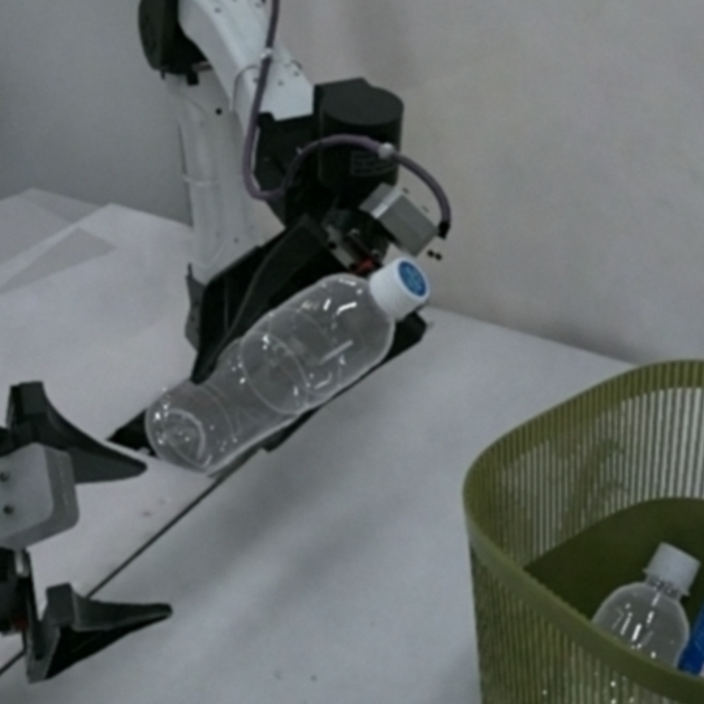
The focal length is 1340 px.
The physical width of the clear plastic bottle near x=244, y=390 comes out to 6.0 centimetres.
Judging by eye, the clear plastic bottle near x=244, y=390 is 81.2 centimetres from the camera.
